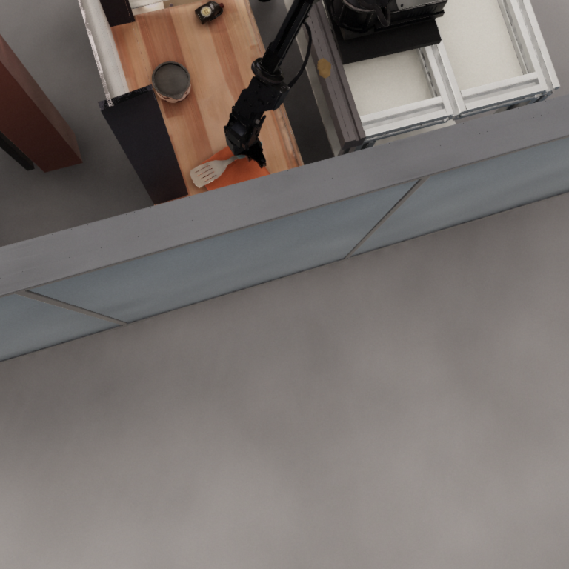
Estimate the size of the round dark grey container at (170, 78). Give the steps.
True size ≈ 7.1 cm
Edge pixels: (171, 61), (171, 102)
Size in pixels = 102 - 61 = 41 px
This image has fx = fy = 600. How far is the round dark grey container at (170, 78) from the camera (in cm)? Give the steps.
Depth = focal length * true size / size in pixels = 600 * 7.1 / 41 = 103.9 cm
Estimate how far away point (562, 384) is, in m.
1.672
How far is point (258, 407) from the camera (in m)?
1.561
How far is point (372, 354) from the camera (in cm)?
161.6
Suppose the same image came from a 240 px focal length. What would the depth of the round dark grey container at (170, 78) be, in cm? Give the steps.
Depth = focal length * true size / size in pixels = 240 * 7.1 / 41 = 41.6 cm
